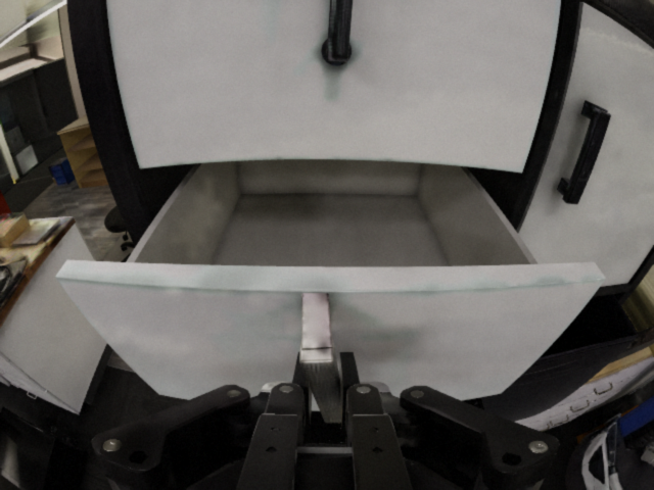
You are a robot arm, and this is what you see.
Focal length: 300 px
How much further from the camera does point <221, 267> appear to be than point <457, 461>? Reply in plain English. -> Along the optical axis, point <221, 267> is offset behind point <457, 461> by 6.0 centimetres.
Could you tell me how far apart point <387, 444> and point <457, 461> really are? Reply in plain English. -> The straight-line distance between point <387, 444> and point <457, 461> is 3.7 centimetres.
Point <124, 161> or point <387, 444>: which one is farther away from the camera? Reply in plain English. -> Given point <124, 161> and point <387, 444>, the farther one from the lens is point <124, 161>.
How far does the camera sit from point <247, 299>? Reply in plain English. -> From the lens, point <247, 299> is about 12.9 centimetres away.
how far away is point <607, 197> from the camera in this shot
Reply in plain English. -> From where the picture was taken, point <607, 197> is about 22.5 centimetres away.
